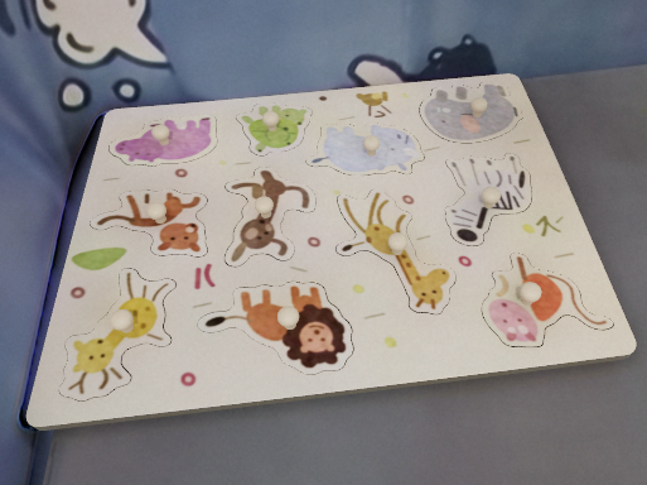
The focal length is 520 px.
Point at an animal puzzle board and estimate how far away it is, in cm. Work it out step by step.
Pixel: (82, 296)
Edge pixels: (63, 271), (580, 211)
Size in the image = √((580 - 63)² + (271 - 211)²) = 520 px
Actual size ≈ 28.7 cm
Depth = focal length × actual size / size in the image = 520 × 28.7 / 520 = 28.7 cm
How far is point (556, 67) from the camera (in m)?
0.396
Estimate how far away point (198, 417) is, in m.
0.240
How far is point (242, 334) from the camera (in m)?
0.258
